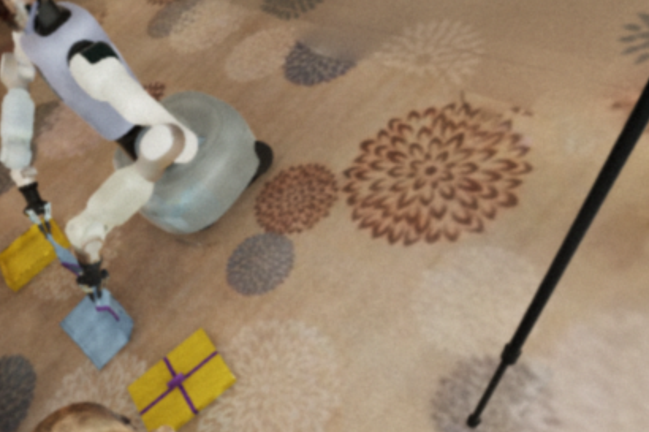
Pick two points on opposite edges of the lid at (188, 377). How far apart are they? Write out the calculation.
True span ≈ 30.4 cm
Edge pixels: (141, 417), (219, 353)
Span in the image = √((219 - 141)² + (417 - 353)²) = 101 px
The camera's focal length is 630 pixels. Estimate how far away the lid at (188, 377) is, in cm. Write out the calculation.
Depth = focal length × true span / span in the image = 630 × 30.4 / 101 = 189.6 cm
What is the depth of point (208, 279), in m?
2.135
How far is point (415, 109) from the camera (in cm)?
219.9
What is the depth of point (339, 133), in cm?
228.5
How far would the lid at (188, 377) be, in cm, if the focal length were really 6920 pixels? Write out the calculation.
Depth = focal length × true span / span in the image = 6920 × 30.4 / 101 = 2082.9 cm
